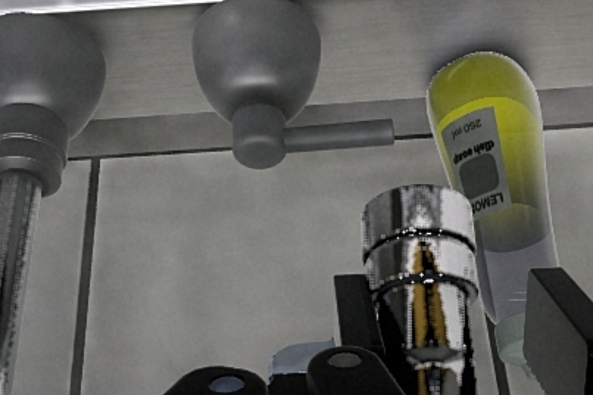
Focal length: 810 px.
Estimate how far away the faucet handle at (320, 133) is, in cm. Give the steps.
Actual size ≈ 6.9 cm
Edge pixels: (232, 133), (394, 133)
Size in pixels = 394 - 232 = 162 px
Depth = focal length · actual size / size in pixels = 810 · 6.9 / 162 = 34.5 cm
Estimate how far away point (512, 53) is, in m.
0.395
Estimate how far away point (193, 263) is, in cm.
41.4
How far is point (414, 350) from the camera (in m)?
0.144
